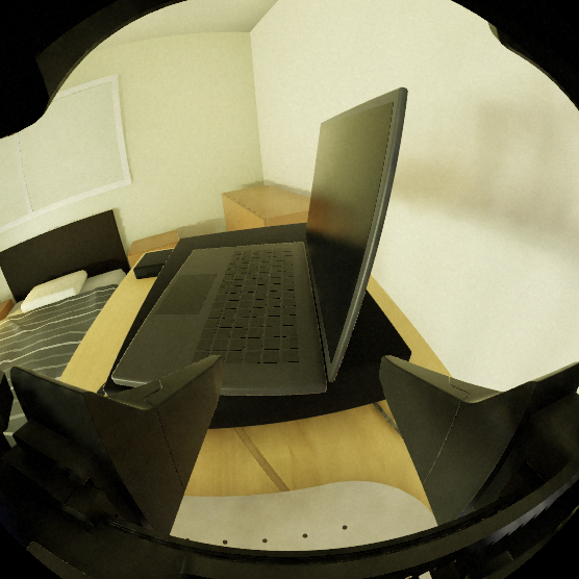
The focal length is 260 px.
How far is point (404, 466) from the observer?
22.7 cm

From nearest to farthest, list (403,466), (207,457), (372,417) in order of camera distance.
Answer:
(403,466)
(207,457)
(372,417)

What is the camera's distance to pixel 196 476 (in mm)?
230

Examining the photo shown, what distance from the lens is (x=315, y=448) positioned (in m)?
0.26

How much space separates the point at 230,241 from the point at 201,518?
0.53 metres

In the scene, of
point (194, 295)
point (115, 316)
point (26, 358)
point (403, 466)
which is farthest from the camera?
point (26, 358)

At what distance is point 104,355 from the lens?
1.280 feet

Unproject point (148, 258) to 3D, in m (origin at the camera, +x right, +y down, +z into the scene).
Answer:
(-0.402, -0.083, 0.664)

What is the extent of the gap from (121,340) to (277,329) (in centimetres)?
34.6

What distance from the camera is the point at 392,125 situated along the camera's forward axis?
0.12 meters

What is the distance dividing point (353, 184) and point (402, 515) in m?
0.32

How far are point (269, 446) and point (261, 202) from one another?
1.60 m

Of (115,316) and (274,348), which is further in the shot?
(115,316)

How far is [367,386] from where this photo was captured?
0.28 m

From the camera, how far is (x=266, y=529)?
6.98 inches

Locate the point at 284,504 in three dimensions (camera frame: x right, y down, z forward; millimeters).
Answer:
(-3, 218, 201)

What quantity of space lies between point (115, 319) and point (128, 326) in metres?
0.06

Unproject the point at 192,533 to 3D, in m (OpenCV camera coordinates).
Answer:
(-0.093, 0.246, 0.166)

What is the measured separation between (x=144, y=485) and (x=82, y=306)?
6.592 ft

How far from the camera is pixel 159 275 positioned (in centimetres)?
45.6

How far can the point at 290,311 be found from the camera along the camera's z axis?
1.043ft

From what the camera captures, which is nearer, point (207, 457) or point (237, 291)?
point (207, 457)

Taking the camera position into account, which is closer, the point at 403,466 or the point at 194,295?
the point at 403,466
